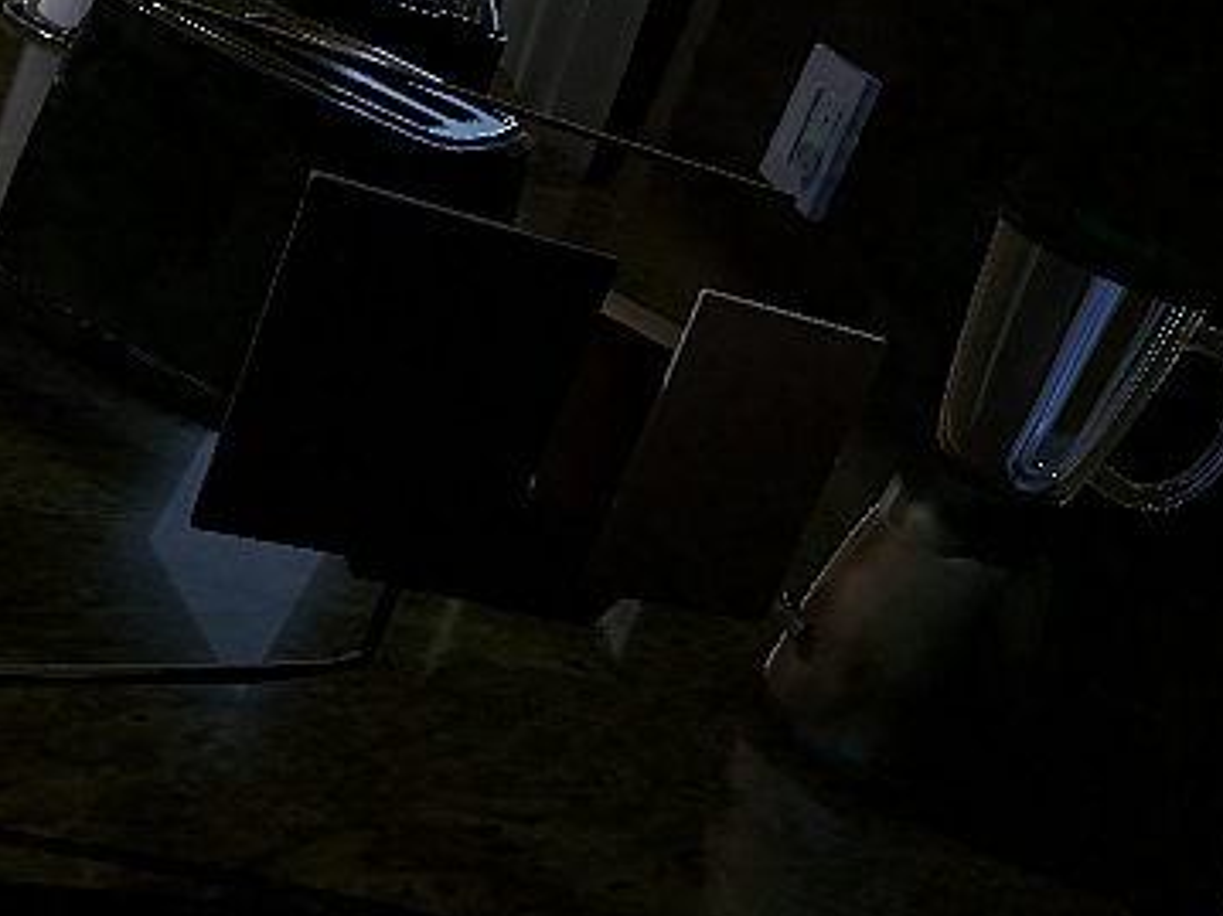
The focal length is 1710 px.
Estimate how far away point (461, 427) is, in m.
0.538
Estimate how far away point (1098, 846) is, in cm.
83.7
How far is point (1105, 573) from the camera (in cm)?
88.4
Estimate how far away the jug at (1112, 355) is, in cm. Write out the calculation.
Real span ≈ 13.1 cm
Endpoints: (1068, 500), (1150, 235)
Span in pixels = √((1150 − 1068)² + (500 − 235)²) = 277 px
Distance = focal length × real span / span in pixels = 1710 × 13.1 / 277 = 80.9 cm
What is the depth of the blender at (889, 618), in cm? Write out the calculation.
Real span ≈ 12.6 cm
Endpoints: (788, 585), (1031, 664)
Span in pixels = √((1031 − 788)² + (664 − 585)²) = 256 px
Distance = focal length × real span / span in pixels = 1710 × 12.6 / 256 = 84.2 cm
